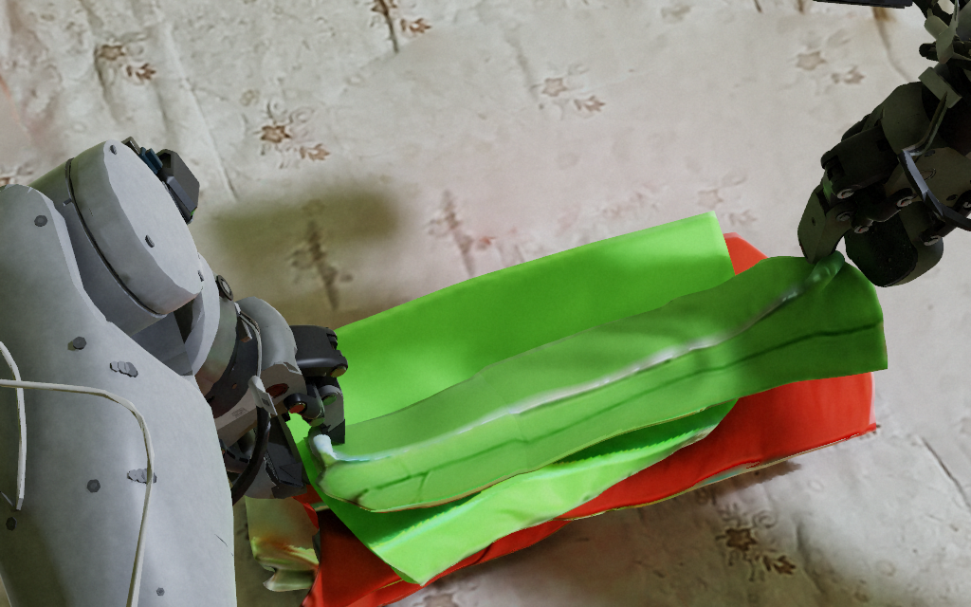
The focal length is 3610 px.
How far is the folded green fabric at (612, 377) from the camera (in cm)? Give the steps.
Physical size: about 30.2 cm
Edges: (315, 469), (877, 297)
Size in pixels = sqrt((877 - 315)^2 + (469 - 297)^2) = 588 px
Distance = focal length * physical size / size in pixels = 3610 * 30.2 / 588 = 185.4 cm
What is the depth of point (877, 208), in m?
1.725
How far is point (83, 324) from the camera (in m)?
1.435
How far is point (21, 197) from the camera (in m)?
1.470
